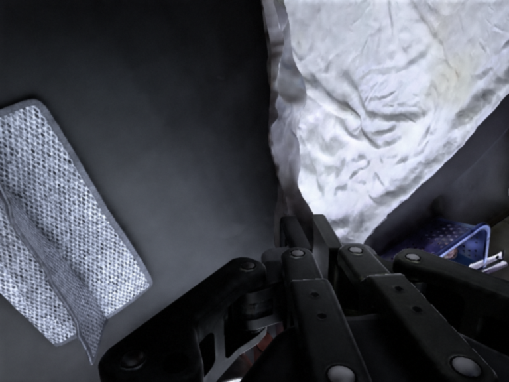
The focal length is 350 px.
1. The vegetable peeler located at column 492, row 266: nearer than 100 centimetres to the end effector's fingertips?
Yes.
